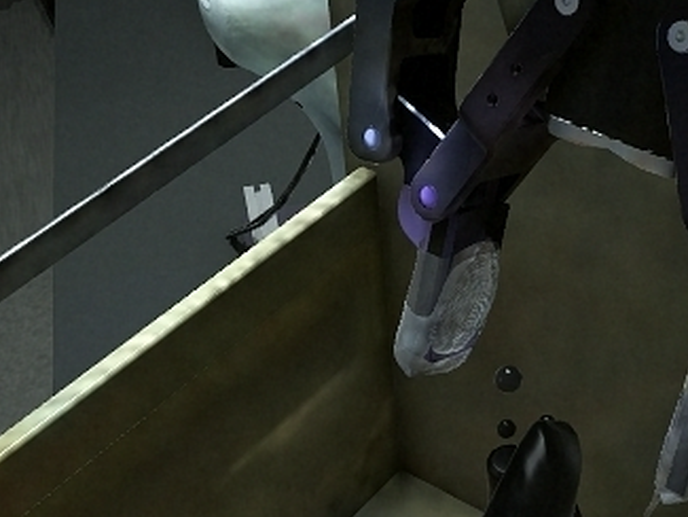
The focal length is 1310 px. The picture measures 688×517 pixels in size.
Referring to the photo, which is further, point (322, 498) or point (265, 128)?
point (265, 128)

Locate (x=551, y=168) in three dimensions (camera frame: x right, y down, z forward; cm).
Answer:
(7.2, -3.1, 45.7)

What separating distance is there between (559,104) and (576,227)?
200 millimetres

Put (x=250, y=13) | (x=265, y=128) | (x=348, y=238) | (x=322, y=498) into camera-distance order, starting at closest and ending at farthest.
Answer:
(x=348, y=238) < (x=322, y=498) < (x=250, y=13) < (x=265, y=128)

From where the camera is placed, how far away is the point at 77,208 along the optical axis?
38.5 centimetres

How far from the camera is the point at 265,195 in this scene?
1.283 m

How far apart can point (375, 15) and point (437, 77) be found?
0.027 meters

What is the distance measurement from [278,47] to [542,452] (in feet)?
1.894

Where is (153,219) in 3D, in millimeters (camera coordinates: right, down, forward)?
(-190, -39, 1334)

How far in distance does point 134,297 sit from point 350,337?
71.6cm

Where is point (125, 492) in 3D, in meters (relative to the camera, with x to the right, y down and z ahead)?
(-0.077, 0.083, 0.467)

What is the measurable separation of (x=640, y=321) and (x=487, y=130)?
0.214m

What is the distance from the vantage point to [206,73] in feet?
5.114

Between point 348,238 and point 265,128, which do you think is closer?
point 348,238

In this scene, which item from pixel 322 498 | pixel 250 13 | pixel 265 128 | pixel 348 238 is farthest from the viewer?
pixel 265 128

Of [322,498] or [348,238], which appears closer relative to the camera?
[348,238]

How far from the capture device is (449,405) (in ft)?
1.872

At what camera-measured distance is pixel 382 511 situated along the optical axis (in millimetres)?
604

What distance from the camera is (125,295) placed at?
1240 mm

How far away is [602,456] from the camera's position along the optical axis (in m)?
0.521

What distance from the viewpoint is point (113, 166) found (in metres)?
1.417

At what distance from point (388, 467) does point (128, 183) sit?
0.857 ft

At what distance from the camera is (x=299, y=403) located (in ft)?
1.755
